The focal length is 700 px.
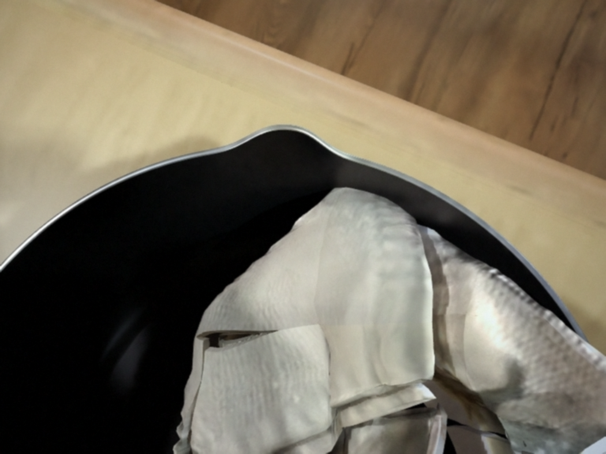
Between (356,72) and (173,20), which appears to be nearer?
(173,20)

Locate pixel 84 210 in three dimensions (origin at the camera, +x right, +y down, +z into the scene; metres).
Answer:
(-0.069, -0.005, 0.221)

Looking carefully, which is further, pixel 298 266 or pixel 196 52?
pixel 196 52

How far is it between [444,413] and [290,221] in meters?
0.106

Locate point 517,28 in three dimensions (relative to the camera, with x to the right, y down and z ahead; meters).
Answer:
(0.353, -0.327, 1.156)

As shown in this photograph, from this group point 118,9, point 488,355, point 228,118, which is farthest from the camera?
point 118,9

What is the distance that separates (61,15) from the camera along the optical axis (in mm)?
343

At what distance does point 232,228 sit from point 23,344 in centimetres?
9.0

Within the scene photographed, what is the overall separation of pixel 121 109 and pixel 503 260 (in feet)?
0.642

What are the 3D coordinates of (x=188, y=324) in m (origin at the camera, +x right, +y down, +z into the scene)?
(-0.048, 0.041, 0.293)

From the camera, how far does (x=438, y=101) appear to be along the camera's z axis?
1137mm

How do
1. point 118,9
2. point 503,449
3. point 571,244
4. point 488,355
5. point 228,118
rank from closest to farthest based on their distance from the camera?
point 488,355
point 503,449
point 571,244
point 228,118
point 118,9

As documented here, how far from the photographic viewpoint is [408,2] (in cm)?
118.9

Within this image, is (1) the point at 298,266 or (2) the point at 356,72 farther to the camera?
(2) the point at 356,72

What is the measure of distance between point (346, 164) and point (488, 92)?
3.217 ft

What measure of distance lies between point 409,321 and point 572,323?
0.146ft

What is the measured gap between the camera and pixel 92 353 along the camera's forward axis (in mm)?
290

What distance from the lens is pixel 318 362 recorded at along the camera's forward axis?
219 millimetres

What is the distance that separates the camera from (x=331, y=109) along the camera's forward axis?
315 millimetres

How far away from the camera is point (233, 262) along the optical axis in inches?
11.72

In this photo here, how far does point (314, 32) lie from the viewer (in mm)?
1193

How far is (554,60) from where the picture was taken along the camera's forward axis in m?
1.135

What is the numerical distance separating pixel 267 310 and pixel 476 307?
0.067 meters
